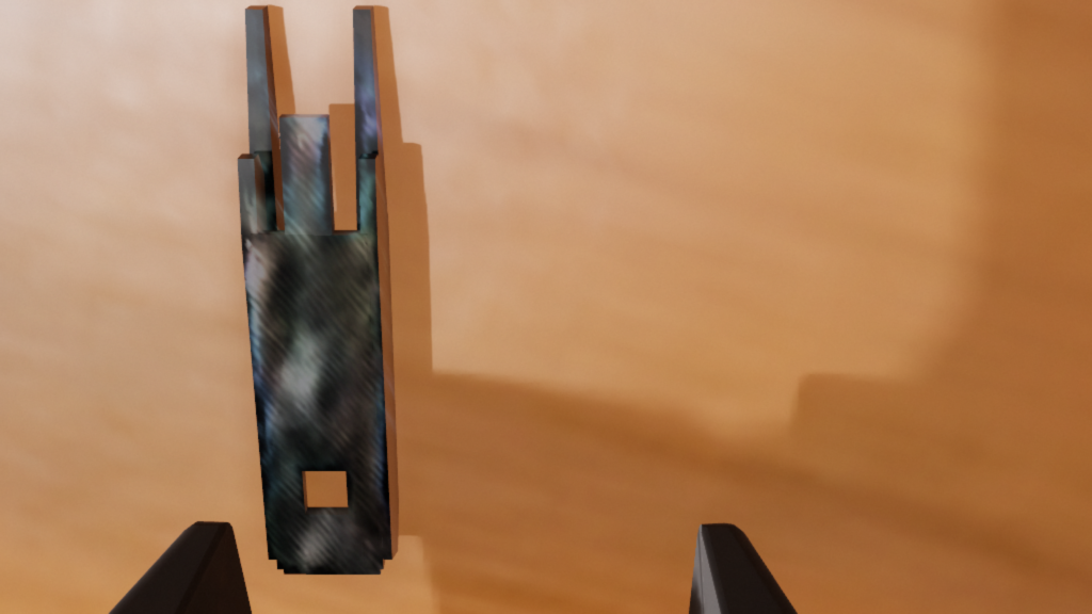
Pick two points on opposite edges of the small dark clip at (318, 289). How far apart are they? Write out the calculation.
Physical size ≈ 1.4 cm
Edge pixels: (246, 293), (391, 286)
Apparent size = sqrt((391 - 246)^2 + (293 - 286)^2) = 145 px
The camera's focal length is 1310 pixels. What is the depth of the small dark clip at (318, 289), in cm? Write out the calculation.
Depth = focal length * physical size / apparent size = 1310 * 1.4 / 145 = 12.6 cm
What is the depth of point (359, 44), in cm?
12.4
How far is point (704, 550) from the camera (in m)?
0.100
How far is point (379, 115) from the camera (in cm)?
12.8
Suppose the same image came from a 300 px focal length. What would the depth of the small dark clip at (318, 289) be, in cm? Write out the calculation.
Depth = focal length * physical size / apparent size = 300 * 1.4 / 145 = 2.9 cm
